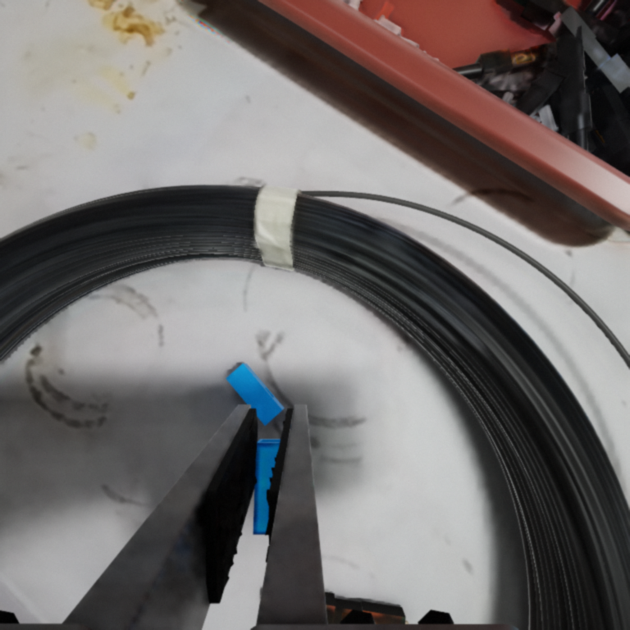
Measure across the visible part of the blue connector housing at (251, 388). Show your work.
Physical size ≈ 2.6 cm
Opposite edges: (235, 369), (274, 416)
Size in pixels = √((274 - 235)² + (416 - 369)²) = 61 px
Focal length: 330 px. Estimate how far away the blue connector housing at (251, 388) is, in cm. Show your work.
Distance from the camera = focal length × physical size / size in pixels = 330 × 2.6 / 61 = 14.1 cm
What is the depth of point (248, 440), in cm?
9.1
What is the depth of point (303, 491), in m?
0.061
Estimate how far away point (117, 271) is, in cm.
14.4
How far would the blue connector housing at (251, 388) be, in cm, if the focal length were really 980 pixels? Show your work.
Distance from the camera = focal length × physical size / size in pixels = 980 × 2.6 / 61 = 41.8 cm
